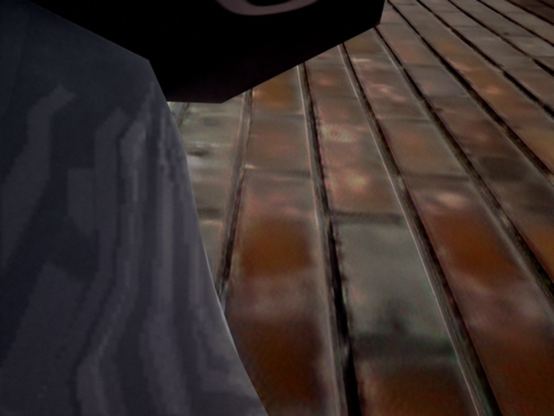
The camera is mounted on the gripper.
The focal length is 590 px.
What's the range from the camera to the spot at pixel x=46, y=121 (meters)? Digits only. 0.083
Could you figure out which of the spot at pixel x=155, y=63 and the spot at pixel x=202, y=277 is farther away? spot at pixel x=155, y=63
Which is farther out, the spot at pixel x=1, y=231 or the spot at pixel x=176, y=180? spot at pixel x=176, y=180
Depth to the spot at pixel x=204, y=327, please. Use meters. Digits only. 0.093
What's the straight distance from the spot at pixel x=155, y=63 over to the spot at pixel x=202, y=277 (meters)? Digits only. 0.078
